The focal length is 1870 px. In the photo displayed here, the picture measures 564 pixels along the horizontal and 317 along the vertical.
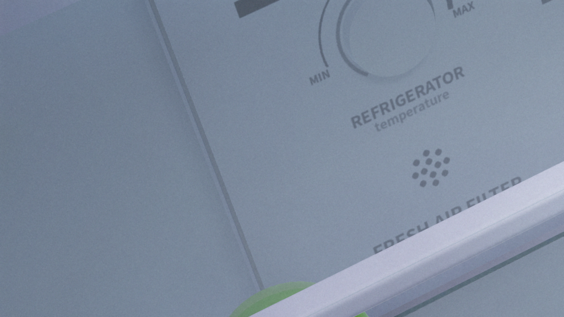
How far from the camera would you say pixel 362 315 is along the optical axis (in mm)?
753

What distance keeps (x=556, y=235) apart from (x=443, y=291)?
0.059 m

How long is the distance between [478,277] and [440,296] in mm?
19

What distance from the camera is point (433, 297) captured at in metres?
0.838

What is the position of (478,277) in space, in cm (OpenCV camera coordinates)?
(8.9, 5.4, 84.2)

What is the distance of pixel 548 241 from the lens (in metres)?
0.849

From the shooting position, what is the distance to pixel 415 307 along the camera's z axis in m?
0.836

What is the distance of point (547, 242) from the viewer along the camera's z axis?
2.784ft

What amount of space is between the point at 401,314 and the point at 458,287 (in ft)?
0.096

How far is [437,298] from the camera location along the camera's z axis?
2.750 ft

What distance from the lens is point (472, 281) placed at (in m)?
0.841

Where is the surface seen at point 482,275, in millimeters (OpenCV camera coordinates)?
(90, 53, 842)

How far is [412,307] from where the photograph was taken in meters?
0.836

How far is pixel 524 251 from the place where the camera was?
84.7 cm

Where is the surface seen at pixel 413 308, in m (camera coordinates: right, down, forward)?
(0.059, 0.067, 0.836)

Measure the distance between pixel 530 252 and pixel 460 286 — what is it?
36mm

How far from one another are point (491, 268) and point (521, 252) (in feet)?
0.053
